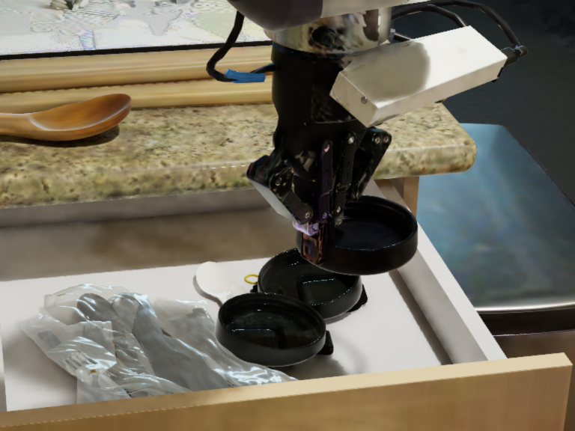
Let me check the distance from the white plastic spoon at [210, 274] to the wrapped utensil at [99, 306].
1. 0.8 feet
2. 0.4 feet
2.
i need the depth for the wooden spoon at [115, 107]
1. 4.3 feet
2. 6.1 feet
3. 3.0 feet
1.
Which object lies further away from the lens, the black lid at [254, 333] or the spot at pixel [446, 185]?
1. the spot at pixel [446, 185]
2. the black lid at [254, 333]
1.
I need the actual distance from the wooden spoon at [115, 107] to the clear plastic wrapper at [84, 354], not the on-screen one.
1. 0.9 feet
2. 0.5 feet
1.
